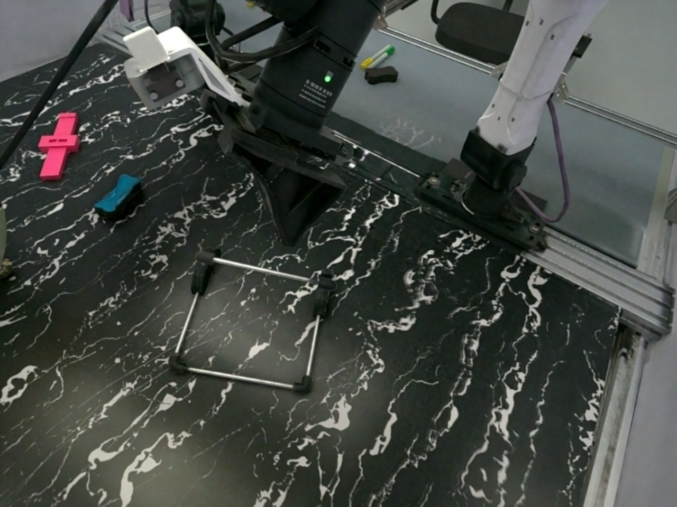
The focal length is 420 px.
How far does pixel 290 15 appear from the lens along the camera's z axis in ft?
0.83

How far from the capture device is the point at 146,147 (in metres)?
0.70

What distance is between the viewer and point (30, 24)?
795 mm

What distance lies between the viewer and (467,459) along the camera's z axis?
0.45 metres

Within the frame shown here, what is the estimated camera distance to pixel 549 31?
0.43 m

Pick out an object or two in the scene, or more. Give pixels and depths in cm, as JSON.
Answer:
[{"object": "black eraser", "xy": [387, 73], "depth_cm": 90.8}, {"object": "easel", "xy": [213, 257], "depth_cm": 42.1}]

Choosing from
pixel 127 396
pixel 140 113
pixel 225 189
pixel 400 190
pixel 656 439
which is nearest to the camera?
pixel 127 396

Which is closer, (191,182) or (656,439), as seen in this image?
(656,439)

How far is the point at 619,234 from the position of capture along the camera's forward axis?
693mm

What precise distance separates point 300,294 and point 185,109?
1.515ft

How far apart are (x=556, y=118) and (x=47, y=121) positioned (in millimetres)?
796

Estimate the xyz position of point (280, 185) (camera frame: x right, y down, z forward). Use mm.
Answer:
(-45, -53, 326)

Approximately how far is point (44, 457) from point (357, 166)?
577 mm

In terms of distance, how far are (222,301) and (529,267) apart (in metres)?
0.45

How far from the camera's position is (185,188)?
0.66 meters

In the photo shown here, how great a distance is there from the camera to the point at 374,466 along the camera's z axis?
43.4 cm

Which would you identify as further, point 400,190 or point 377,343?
point 400,190

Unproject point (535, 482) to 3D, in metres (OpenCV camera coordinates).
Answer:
(0.207, 0.242, 0.440)
